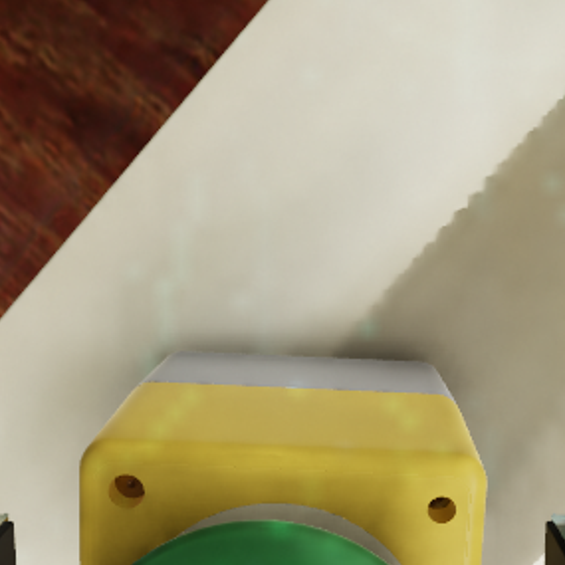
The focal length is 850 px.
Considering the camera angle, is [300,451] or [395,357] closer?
[300,451]

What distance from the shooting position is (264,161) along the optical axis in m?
0.199

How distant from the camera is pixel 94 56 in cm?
46.2

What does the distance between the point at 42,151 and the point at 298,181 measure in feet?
1.010

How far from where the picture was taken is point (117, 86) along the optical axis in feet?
1.522

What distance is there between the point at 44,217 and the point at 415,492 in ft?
1.243

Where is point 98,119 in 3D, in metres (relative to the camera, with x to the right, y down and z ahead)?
(-0.100, -0.088, 0.467)

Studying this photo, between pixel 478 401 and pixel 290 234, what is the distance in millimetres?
61

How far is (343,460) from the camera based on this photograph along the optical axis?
0.139 meters

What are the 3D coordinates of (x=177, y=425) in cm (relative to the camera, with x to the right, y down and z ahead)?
(-1.8, 2.5, 15.0)

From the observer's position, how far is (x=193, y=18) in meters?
0.456

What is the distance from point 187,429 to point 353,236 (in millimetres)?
72

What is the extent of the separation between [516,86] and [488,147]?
1.5 centimetres

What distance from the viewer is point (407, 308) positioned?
20.2 centimetres

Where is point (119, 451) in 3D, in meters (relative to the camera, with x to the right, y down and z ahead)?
(-0.027, 0.028, 0.141)

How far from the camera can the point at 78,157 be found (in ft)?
1.547

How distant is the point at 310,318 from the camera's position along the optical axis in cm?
20.4

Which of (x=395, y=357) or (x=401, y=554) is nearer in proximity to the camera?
(x=401, y=554)

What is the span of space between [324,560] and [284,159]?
10.4 cm

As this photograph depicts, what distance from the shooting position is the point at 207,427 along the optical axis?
150 millimetres
